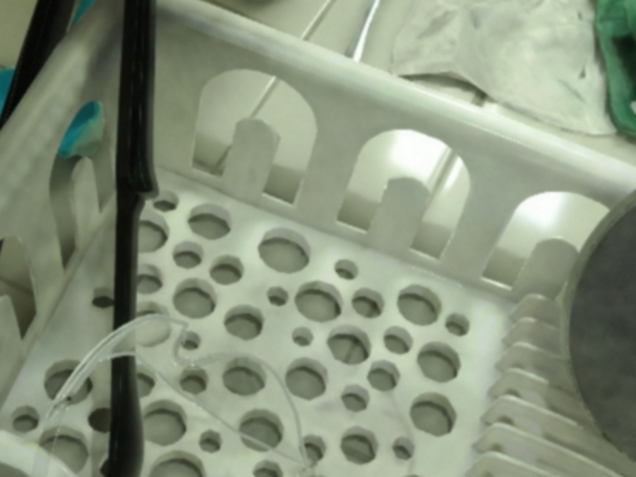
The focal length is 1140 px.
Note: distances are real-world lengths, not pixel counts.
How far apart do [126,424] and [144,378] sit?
79 mm

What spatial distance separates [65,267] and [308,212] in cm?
12.3

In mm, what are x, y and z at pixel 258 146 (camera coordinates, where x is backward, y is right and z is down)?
(-566, -29, -46)

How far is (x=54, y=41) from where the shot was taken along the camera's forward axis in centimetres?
51.4

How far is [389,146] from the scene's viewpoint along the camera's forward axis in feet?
2.14

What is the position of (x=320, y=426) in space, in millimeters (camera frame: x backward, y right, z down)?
(-539, 2, 87)

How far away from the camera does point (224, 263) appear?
586mm

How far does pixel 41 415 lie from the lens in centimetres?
52.2

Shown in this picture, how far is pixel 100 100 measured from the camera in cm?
52.6

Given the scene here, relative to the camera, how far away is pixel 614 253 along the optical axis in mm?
498

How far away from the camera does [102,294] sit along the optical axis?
1.855 ft

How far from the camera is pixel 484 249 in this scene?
1.864 ft

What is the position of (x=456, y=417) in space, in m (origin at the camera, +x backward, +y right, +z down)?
(-0.555, 0.067, 0.086)

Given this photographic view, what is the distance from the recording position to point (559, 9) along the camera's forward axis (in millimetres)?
728
